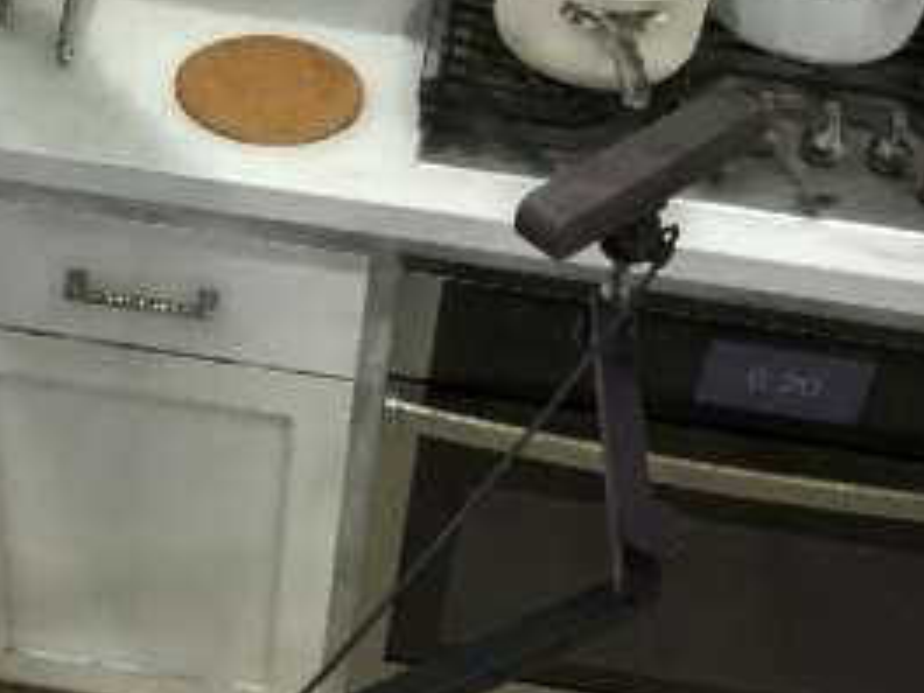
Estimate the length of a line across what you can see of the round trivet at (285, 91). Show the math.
True size ≈ 18.2 cm
Edge pixels: (175, 91), (364, 91)
Size in pixels = 364 - 175 = 189 px
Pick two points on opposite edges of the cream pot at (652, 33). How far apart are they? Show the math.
True size ≈ 19.4 cm
Edge pixels: (493, 10), (696, 47)
Size in pixels = √((696 - 493)² + (47 - 10)²) = 206 px
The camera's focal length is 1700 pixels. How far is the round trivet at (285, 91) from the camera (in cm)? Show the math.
Depth = focal length × true size / size in pixels = 1700 × 18.2 / 189 = 163.7 cm
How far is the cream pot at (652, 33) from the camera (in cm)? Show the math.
Depth = focal length × true size / size in pixels = 1700 × 19.4 / 206 = 160.1 cm
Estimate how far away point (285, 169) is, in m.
1.56
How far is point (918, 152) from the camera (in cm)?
166.8
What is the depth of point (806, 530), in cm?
174.2
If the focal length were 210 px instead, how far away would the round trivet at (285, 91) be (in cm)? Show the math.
Depth = focal length × true size / size in pixels = 210 × 18.2 / 189 = 20.2 cm
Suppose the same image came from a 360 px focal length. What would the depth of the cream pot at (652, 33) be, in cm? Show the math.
Depth = focal length × true size / size in pixels = 360 × 19.4 / 206 = 33.9 cm
